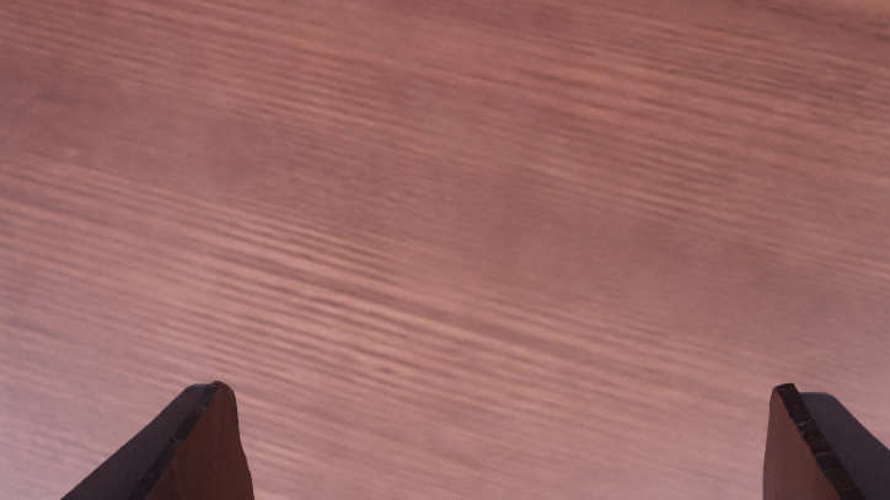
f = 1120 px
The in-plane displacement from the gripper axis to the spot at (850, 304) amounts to 2.3 in to the right and 2.0 in down.
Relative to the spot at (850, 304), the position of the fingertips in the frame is lower.
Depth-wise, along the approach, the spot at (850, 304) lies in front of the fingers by 3.3 in.
